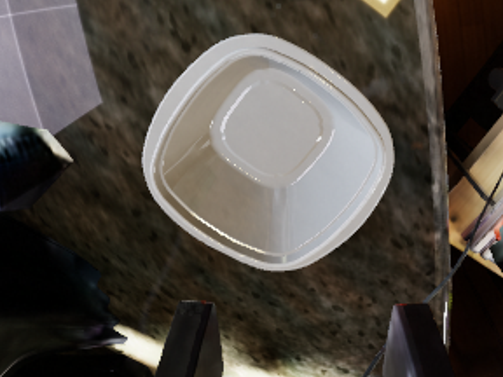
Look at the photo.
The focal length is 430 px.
Please work out how wide the container is. -> 17.5cm, roughly.
